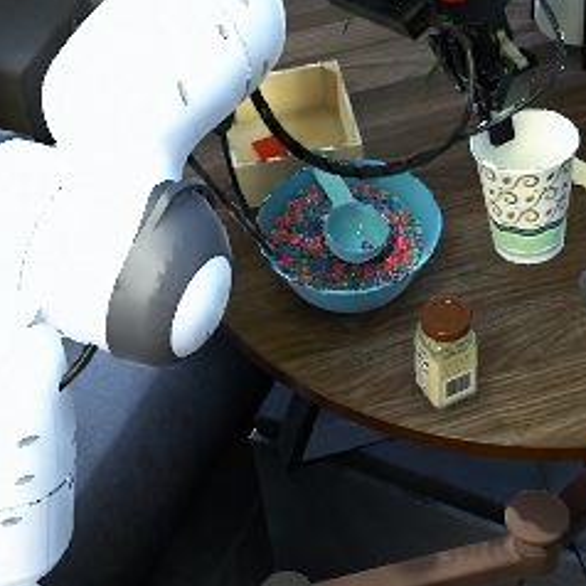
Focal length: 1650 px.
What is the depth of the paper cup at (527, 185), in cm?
135.0
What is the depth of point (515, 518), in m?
1.010
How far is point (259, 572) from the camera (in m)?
2.609
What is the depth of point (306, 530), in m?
2.169
